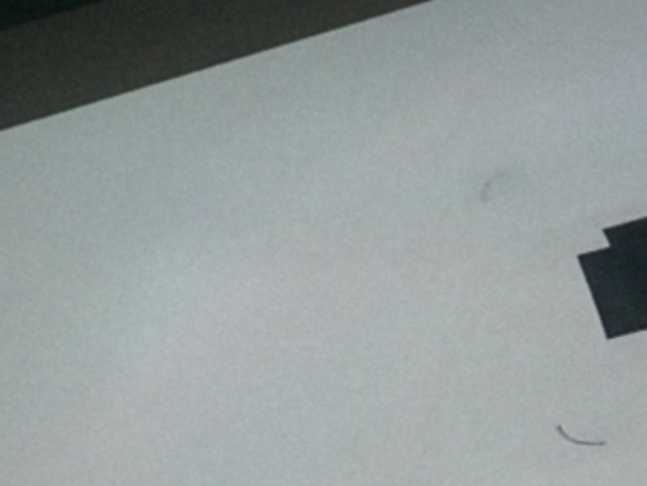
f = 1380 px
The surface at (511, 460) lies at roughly 0.801 metres from the camera.
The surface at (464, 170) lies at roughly 1.095 metres from the camera.
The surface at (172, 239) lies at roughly 1.146 metres from the camera.
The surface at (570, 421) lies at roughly 0.813 metres from the camera.
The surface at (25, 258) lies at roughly 1.198 metres from the camera.
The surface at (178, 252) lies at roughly 1.126 metres from the camera.
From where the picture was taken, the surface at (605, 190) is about 1.009 metres away.
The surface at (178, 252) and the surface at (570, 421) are 0.421 metres apart.
